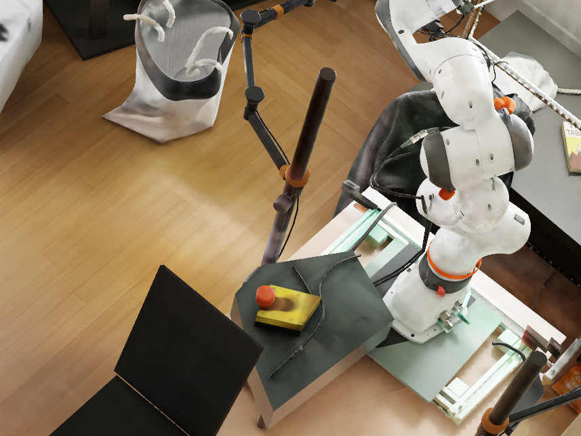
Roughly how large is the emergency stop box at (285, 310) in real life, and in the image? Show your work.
Physical span ≈ 12.5 cm
Edges: (258, 304), (312, 317)
Span in the image = √((312 - 258)² + (317 - 304)²) = 56 px
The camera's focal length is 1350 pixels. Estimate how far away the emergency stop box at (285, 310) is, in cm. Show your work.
Depth = focal length · physical span / span in the image = 1350 · 12.5 / 56 = 301.3 cm
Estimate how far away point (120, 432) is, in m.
2.802
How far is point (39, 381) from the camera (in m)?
3.640
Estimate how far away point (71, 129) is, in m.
4.076
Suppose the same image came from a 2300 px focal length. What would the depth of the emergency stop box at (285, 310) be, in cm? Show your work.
Depth = focal length · physical span / span in the image = 2300 · 12.5 / 56 = 513.4 cm
